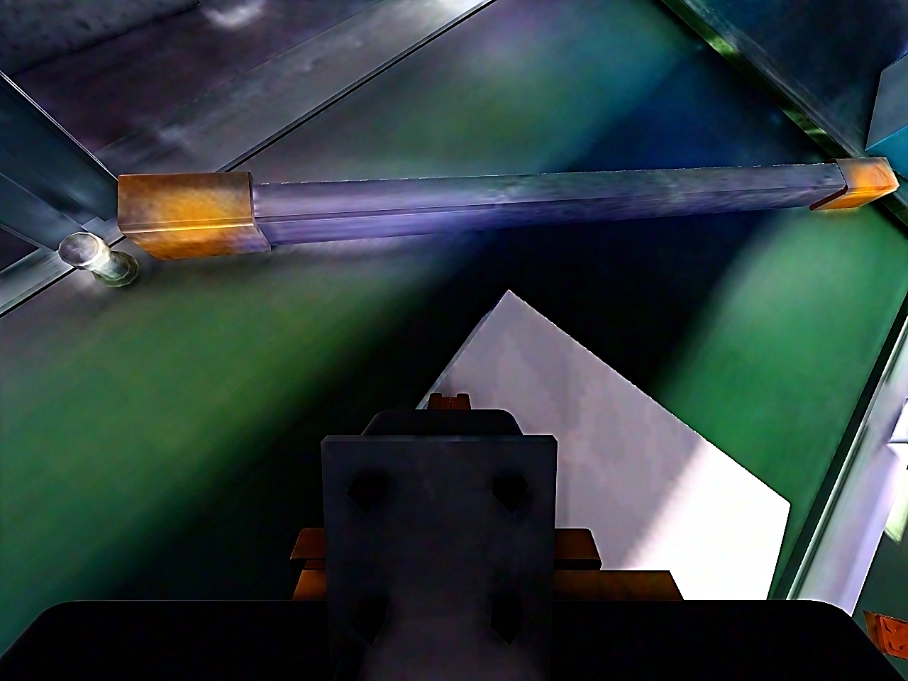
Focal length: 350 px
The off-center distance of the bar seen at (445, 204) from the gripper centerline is 0.3 cm left.
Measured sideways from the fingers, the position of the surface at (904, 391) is 31.6 cm right.
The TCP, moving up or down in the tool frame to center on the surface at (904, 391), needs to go 6.4 cm down.
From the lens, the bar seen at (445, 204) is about 18.6 cm away.
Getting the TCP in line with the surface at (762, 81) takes 25.4 cm right and 12.9 cm up.
